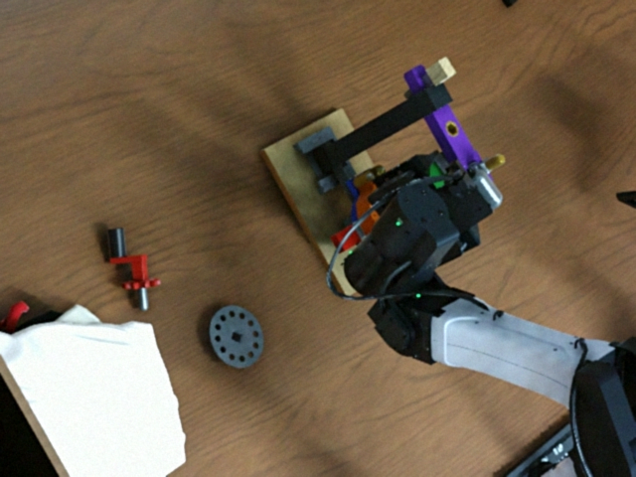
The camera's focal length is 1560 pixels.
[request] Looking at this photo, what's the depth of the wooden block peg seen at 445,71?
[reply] 1.65 metres
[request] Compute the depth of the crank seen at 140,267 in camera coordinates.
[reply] 1.62 metres
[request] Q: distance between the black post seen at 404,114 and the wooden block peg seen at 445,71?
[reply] 0.08 metres
